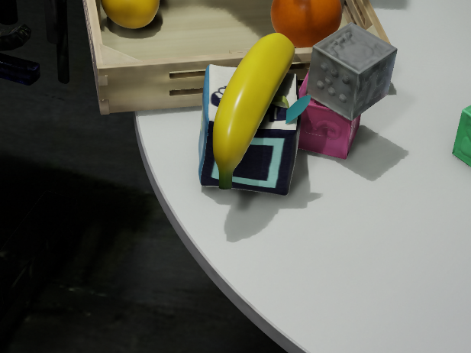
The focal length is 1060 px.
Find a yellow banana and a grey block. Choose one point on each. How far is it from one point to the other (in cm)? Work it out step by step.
Yellow banana: at (259, 84), depth ≈ 86.9 cm
Grey block: at (359, 72), depth ≈ 89.7 cm
Difference across the image ≈ 8.4 cm
Depth difference = 89.7 - 86.9 = 2.8 cm
Distance = √(difference across the image² + depth difference²) = √(8.4² + 2.8²) = 8.9 cm
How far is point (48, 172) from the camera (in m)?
2.022
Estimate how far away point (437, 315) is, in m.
0.852
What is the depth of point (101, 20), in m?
1.105
